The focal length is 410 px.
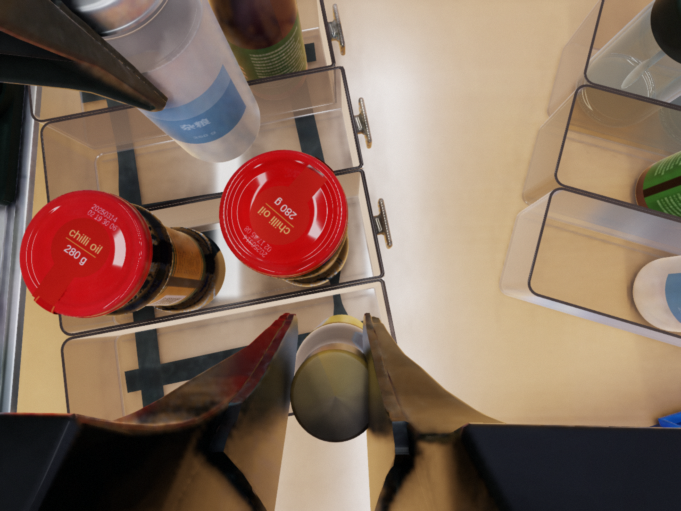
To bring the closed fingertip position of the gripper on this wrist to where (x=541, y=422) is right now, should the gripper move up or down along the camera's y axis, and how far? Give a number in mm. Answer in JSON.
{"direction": "down", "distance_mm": 114}

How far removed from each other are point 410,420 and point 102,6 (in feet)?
0.504

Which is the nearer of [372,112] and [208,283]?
[208,283]

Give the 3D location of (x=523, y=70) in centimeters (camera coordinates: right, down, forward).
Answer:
(16.1, -16.3, 35.8)

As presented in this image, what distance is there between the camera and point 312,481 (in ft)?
1.063

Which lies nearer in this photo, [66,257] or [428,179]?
[66,257]

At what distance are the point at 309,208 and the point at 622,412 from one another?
0.307 metres

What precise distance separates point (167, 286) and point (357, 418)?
0.178 meters

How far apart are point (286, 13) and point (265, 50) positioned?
0.029m

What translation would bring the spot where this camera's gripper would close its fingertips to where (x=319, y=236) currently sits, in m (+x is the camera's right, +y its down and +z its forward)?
(-0.010, -0.029, 0.065)

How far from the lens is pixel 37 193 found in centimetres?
35.6

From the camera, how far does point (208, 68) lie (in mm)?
185

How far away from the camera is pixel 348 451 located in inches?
12.83

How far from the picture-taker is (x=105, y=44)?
0.454ft

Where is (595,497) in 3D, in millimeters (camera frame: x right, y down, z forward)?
(18, 18, 29)

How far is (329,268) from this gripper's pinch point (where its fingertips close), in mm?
162

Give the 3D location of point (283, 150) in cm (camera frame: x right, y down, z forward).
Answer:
(-2.9, -5.5, 21.0)

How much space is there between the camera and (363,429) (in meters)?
0.119

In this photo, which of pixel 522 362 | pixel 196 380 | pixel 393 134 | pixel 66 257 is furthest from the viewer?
pixel 393 134

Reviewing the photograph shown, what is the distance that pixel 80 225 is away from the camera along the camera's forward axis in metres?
0.208

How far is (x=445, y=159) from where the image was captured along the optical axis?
13.82 inches

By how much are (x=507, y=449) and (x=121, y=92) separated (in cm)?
19.2

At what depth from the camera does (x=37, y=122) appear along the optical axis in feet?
1.219

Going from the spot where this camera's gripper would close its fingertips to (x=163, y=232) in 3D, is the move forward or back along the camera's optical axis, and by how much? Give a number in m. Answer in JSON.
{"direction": "forward", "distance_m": 0.094}

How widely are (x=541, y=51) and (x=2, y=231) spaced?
502 mm

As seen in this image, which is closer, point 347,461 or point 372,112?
point 347,461

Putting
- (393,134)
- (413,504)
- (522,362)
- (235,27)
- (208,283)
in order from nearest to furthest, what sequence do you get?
1. (413,504)
2. (235,27)
3. (208,283)
4. (522,362)
5. (393,134)
